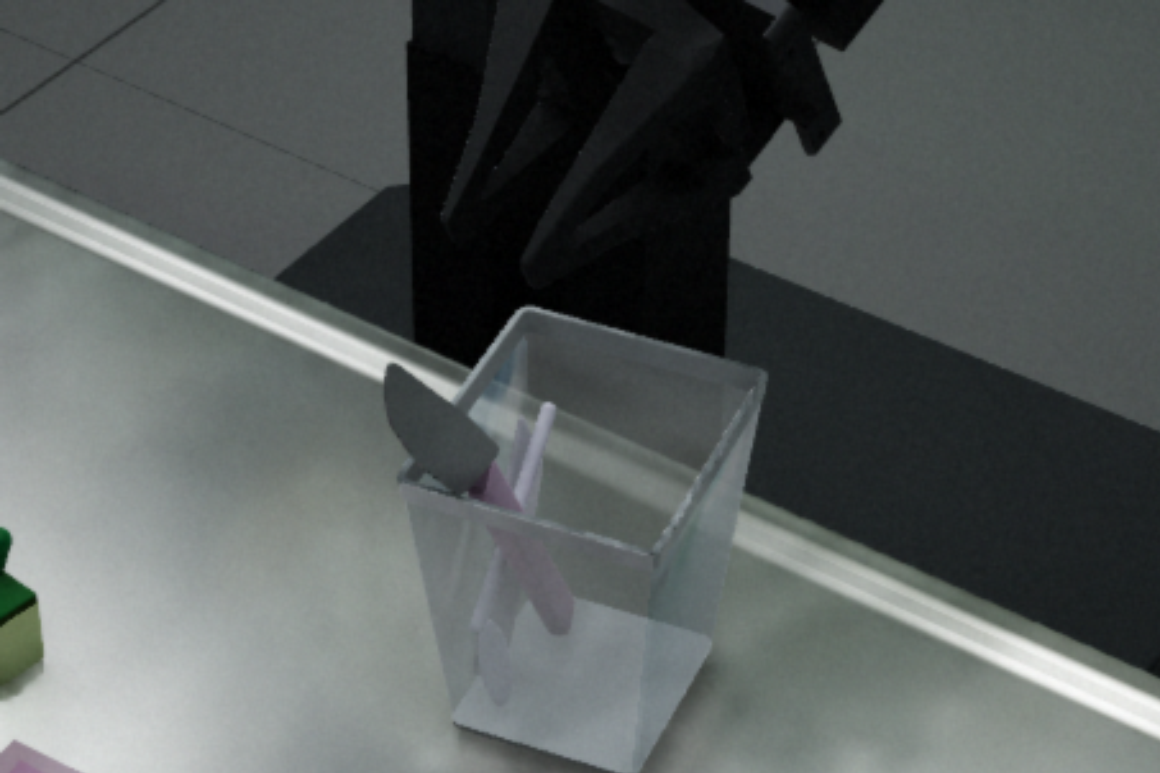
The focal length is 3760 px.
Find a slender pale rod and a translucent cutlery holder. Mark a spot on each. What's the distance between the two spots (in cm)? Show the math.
Slender pale rod: pixel (533, 449), depth ~ 120.6 cm
Translucent cutlery holder: pixel (551, 666), depth ~ 116.7 cm
Gap in the image plane ~ 6.7 cm
Depth gap = 120.6 - 116.7 = 3.9 cm
Distance = sqrt(gap in the image plane**2 + depth gap**2) = sqrt(6.7**2 + 3.9**2) = 7.8 cm
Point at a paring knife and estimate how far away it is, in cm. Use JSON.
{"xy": [449, 446], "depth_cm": 112.7}
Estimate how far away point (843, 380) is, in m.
2.229
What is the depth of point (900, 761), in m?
1.209
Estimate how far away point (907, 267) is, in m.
2.733
